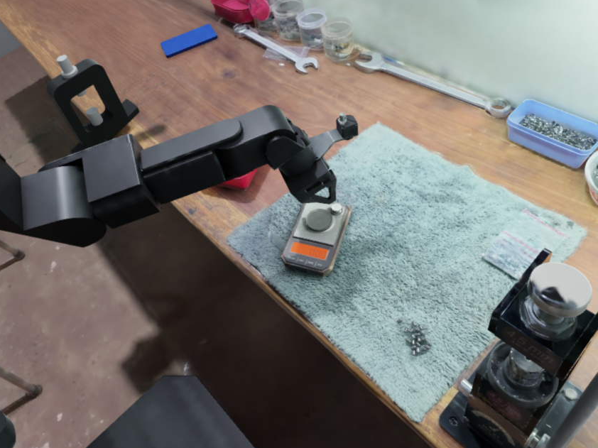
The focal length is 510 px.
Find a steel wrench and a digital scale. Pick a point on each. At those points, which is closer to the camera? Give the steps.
Steel wrench: at (373, 67), depth ≈ 114.5 cm
Digital scale: at (307, 243), depth ≈ 85.2 cm
Compare the depths: 85.2 < 114.5
Closer to the camera: digital scale
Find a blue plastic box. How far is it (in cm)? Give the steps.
Location: (577, 155)
Edges: (544, 154), (560, 110)
Size in pixels = sqrt((560 - 544)^2 + (154 - 110)^2) = 47 px
True size ≈ 8.4 cm
Distance = focal length * true size / size in pixels = 510 * 8.4 / 47 = 91.1 cm
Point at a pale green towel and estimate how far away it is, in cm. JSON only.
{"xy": [438, 203], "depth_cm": 86.5}
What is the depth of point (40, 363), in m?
1.68
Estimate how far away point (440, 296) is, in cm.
75.5
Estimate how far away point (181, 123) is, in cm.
117.4
